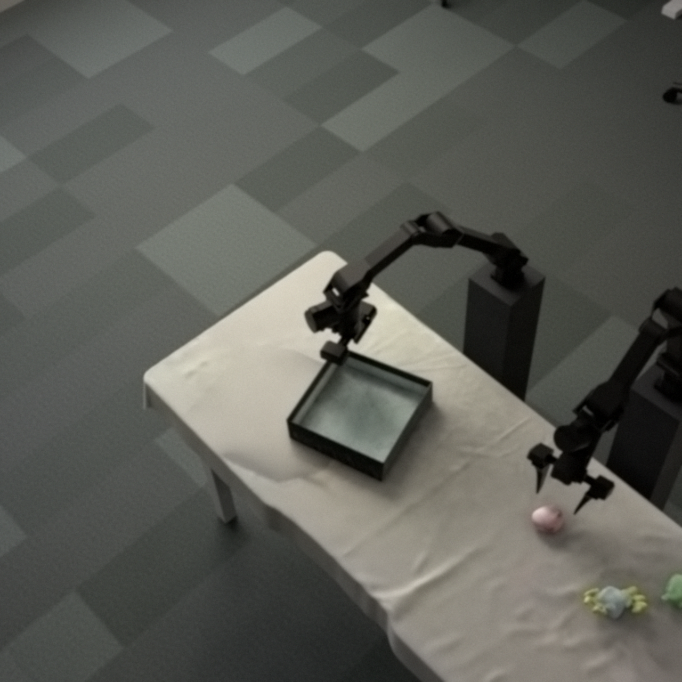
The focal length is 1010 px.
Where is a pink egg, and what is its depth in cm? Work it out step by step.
Pixel: (551, 515)
Edges: (534, 526), (562, 512)
Size in the image = √((562 − 534)² + (526 − 512)²) = 31 px
Physical size ≈ 6.6 cm
Depth = focal length × physical size / size in the image = 1010 × 6.6 / 31 = 215.0 cm
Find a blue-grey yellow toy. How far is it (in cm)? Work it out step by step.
Pixel: (614, 602)
Edges: (583, 602), (643, 602)
Size in the image = 643 − 583 = 60 px
Physical size ≈ 12.5 cm
Depth = focal length × physical size / size in the image = 1010 × 12.5 / 60 = 210.4 cm
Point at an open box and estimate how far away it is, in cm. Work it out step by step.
Pixel: (374, 416)
Edges: (309, 385), (411, 434)
Size in the image = √((411 − 309)² + (434 − 385)²) = 113 px
Physical size ≈ 27.0 cm
Depth = focal length × physical size / size in the image = 1010 × 27.0 / 113 = 241.3 cm
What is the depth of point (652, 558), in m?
2.166
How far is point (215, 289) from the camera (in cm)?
368.3
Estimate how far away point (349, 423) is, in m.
2.412
